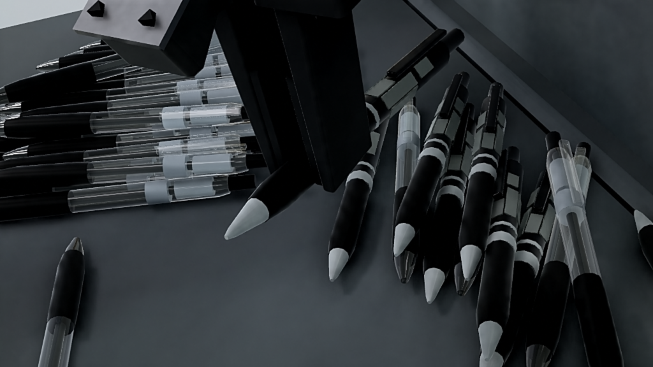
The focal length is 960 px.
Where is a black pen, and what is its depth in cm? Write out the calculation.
Position in the image: (407, 85)
Endpoints: (397, 61), (421, 87)
Apparent size = sqrt((421 - 397)^2 + (87 - 61)^2) = 35 px
True size: about 1.3 cm
Distance from the camera = focal length * true size / apparent size = 960 * 1.3 / 35 = 35.7 cm
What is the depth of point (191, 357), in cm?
34.8
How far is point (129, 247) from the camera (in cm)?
41.0
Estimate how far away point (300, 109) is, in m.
0.273
